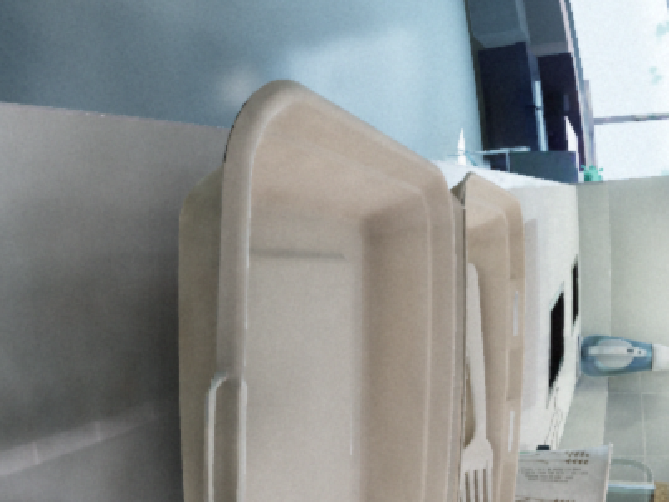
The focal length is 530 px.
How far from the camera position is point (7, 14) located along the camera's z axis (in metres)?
0.831

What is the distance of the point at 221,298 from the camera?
0.086 metres

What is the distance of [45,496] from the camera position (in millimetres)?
101

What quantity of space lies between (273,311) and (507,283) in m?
0.241

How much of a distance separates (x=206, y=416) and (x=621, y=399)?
1533 millimetres

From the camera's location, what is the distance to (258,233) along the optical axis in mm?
146

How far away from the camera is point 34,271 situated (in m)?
0.103

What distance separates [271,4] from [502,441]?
1.618 meters

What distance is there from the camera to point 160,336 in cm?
13.5

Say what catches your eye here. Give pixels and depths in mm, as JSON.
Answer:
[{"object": "cream plastic fork", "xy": [477, 461], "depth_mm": 330}]

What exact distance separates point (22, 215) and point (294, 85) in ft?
0.215

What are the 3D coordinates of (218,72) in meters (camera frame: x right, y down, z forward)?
(-0.324, -0.498, 1.392)

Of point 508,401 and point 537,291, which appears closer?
point 508,401

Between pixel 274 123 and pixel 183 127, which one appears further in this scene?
pixel 183 127

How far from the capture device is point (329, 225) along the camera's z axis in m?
0.184

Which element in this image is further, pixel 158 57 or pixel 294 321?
pixel 158 57

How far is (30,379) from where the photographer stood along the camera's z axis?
0.101m

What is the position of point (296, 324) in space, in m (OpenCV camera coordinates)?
(-0.011, 0.022, 0.158)
